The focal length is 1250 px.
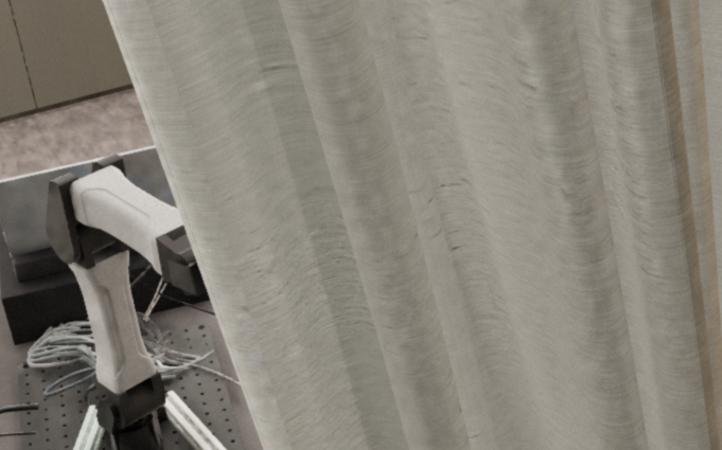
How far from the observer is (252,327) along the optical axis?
100.4 cm

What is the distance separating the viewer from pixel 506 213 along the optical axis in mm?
1121

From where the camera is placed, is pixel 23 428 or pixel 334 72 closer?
pixel 334 72

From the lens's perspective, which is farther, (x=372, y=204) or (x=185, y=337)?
(x=185, y=337)

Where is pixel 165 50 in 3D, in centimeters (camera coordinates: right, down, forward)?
(-15.0, -13.5, 96.5)

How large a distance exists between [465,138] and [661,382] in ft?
0.892

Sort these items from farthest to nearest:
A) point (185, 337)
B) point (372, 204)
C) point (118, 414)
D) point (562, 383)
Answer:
point (185, 337) > point (118, 414) > point (562, 383) > point (372, 204)

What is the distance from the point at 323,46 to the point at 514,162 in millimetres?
243

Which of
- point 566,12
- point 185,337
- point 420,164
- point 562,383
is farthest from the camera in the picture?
point 185,337

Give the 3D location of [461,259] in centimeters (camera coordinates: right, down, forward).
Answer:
(10.1, 3.5, 125.3)

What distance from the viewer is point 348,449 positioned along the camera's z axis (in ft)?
4.009

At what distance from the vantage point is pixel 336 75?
91.0 cm

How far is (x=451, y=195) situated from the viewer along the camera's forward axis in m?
1.207

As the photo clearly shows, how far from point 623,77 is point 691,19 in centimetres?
25.3

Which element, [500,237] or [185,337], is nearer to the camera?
[500,237]

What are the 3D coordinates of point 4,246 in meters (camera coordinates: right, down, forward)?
(-0.614, 0.037, 2.159)

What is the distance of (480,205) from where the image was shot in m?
1.159

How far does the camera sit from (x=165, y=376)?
1887mm

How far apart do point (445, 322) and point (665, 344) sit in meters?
0.222

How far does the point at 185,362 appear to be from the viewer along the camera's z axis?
192.8 cm

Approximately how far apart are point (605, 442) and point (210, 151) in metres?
0.440

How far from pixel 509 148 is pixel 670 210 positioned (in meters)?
0.158

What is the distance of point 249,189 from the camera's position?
3.429 ft
